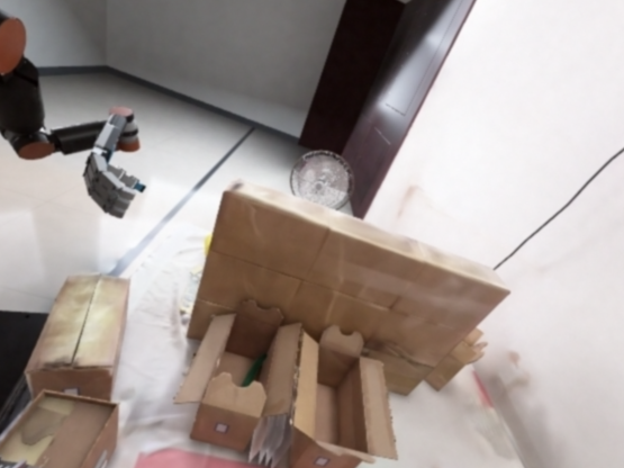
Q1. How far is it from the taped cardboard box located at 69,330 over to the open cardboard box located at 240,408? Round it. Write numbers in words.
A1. Thirty-three centimetres.

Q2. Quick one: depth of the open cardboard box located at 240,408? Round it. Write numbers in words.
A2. Fifty-two centimetres.

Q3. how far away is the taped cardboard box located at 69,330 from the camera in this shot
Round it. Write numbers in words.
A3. Fifty-one centimetres.

